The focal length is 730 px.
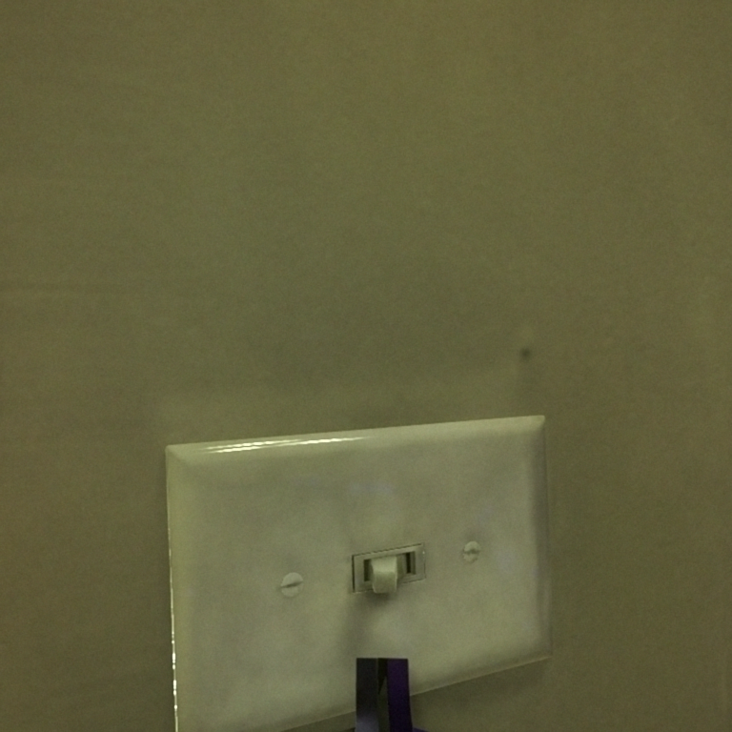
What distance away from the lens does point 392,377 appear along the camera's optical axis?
22.2cm

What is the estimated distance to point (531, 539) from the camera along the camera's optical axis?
237mm

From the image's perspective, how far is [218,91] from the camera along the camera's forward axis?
0.651 ft

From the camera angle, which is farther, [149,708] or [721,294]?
[721,294]

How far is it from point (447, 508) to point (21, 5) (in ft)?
0.580

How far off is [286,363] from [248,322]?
0.016 metres

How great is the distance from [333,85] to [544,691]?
208 millimetres

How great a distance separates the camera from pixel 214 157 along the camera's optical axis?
19.8 centimetres

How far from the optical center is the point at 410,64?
0.740 ft

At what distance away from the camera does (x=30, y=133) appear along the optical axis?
17.7 centimetres

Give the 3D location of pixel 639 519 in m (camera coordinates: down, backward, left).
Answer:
(0.056, -0.267, -0.100)

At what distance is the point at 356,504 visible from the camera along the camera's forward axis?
209 mm

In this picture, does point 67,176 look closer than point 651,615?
Yes

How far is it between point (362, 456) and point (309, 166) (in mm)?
85

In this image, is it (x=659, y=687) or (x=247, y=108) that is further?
(x=659, y=687)

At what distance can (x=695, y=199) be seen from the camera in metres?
0.283

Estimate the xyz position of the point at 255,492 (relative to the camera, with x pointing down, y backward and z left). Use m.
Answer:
(0.034, -0.196, 0.030)
